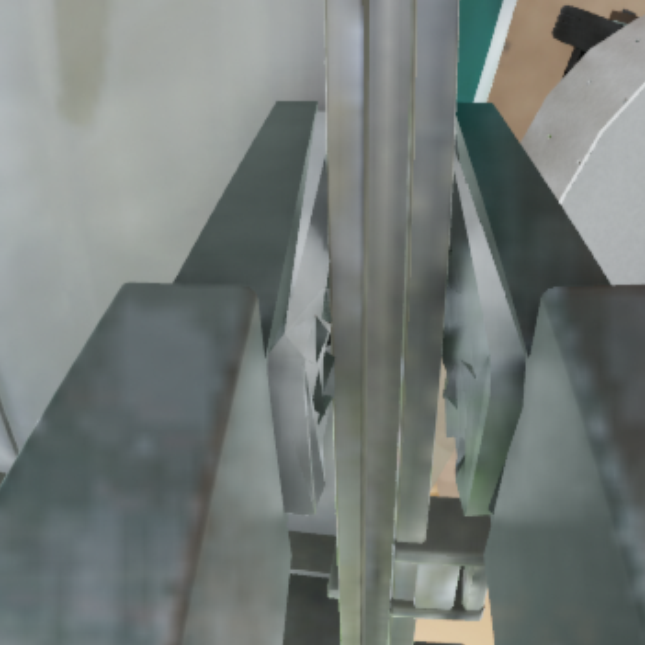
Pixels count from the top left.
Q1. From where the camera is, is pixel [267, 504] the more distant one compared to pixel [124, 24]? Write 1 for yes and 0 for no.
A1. 0

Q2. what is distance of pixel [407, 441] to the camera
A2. About 5.6 cm.

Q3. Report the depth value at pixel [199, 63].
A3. That's 7.2 cm.

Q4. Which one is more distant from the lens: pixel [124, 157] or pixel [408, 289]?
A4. pixel [124, 157]

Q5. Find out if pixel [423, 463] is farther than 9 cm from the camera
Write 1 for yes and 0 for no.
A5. 0

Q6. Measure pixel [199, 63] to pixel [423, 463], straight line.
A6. 5.0 cm or so.

